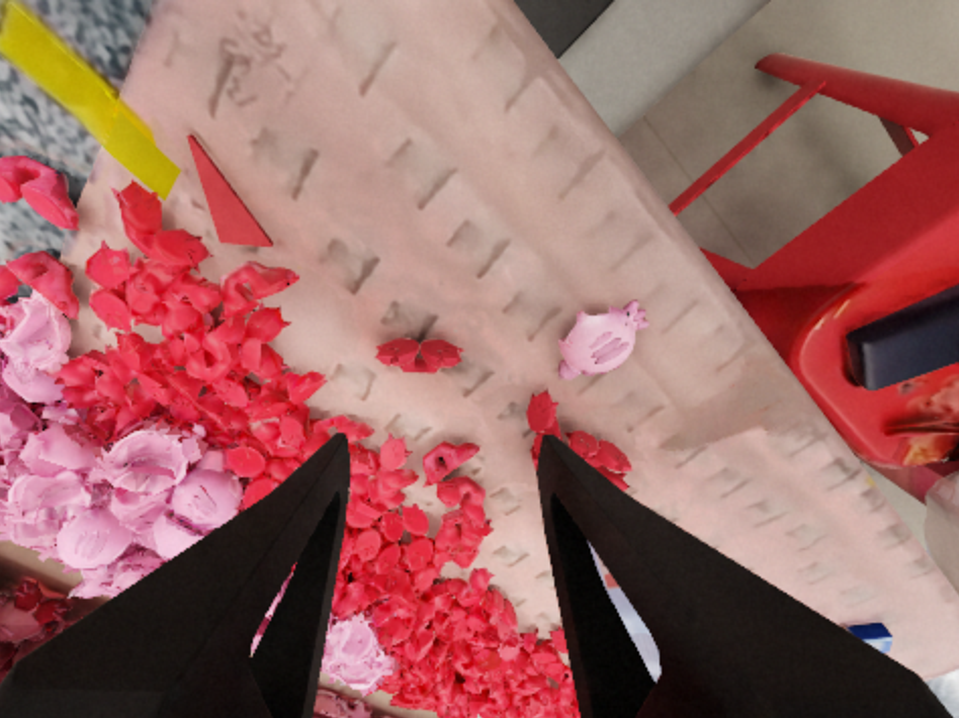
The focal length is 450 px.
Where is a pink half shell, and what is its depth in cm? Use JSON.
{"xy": [47, 336], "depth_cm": 19.3}
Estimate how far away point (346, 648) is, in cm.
25.3
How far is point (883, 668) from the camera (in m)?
0.046
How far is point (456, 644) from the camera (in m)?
0.300
